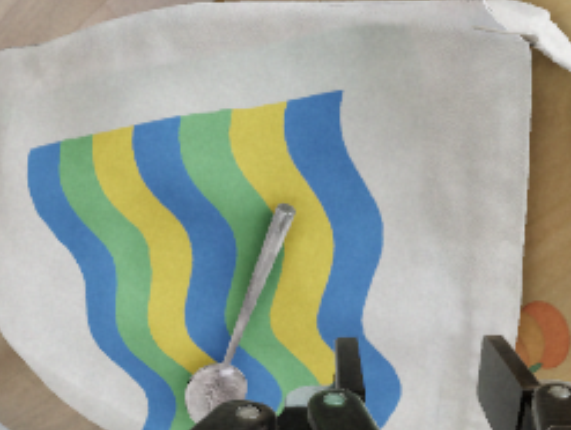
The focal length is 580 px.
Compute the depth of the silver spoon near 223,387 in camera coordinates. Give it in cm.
~32.2 cm
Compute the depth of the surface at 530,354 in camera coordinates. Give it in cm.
~28.8 cm
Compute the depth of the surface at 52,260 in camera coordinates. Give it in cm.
~28.4 cm
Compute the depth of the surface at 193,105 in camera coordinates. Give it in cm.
~23.1 cm
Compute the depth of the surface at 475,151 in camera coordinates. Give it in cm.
~21.7 cm
